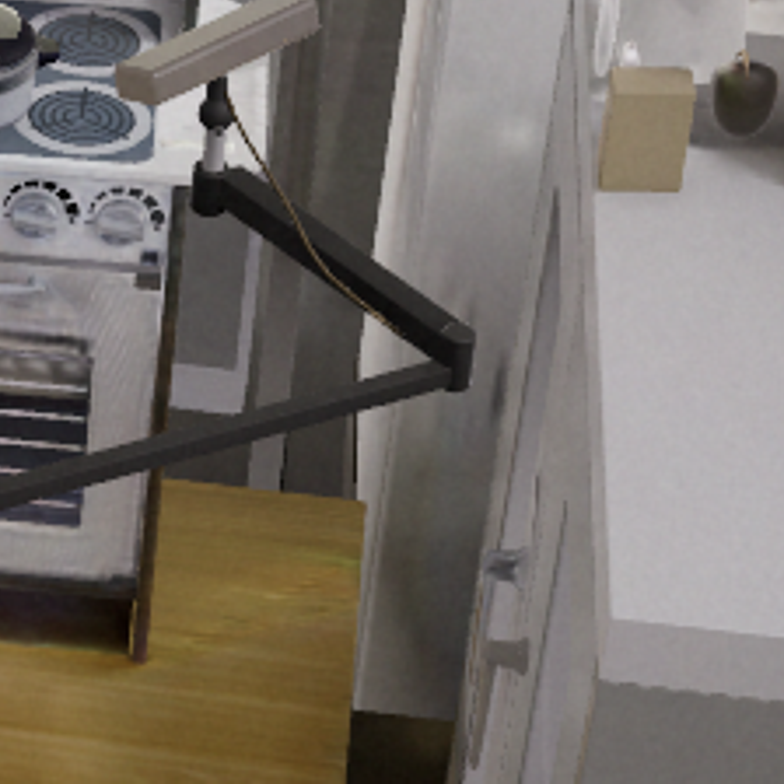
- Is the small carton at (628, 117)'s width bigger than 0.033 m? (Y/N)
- Y.
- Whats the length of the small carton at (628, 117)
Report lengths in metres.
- 0.09 m.
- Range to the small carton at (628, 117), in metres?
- 3.01 m.
